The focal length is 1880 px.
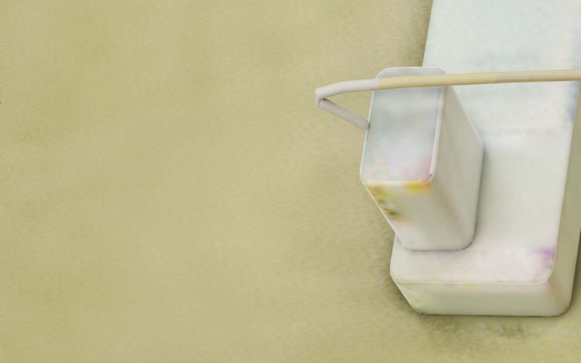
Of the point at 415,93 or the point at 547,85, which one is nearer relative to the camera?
the point at 415,93

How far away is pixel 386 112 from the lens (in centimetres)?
57.0

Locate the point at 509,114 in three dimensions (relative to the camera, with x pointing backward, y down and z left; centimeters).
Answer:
(-60.9, -2.2, -7.1)

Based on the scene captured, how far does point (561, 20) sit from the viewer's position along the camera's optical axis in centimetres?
61.9

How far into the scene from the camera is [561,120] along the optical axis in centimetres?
60.2

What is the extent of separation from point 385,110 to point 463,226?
45mm

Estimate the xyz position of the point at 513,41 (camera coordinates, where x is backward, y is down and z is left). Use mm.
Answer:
(-622, -46, -74)

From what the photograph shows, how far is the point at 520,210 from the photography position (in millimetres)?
591

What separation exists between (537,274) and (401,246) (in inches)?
1.83

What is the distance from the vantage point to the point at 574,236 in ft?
1.979

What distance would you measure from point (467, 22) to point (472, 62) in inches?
0.65

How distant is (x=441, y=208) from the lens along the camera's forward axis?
1.865 feet

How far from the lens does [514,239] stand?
1.927 feet

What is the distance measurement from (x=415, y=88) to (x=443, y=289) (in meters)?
0.068

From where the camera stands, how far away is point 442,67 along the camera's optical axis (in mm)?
627

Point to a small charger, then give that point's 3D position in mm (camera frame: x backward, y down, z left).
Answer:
(428, 168), at (-555, -4, -41)

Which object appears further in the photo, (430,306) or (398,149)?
(430,306)
